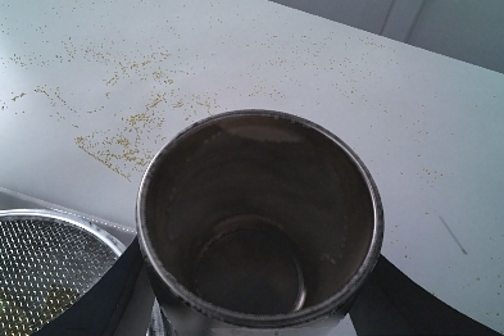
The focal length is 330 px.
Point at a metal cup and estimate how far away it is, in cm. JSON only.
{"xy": [294, 236], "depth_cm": 15.5}
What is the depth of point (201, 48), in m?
0.439
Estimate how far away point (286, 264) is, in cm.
15.3
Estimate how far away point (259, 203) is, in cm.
15.5
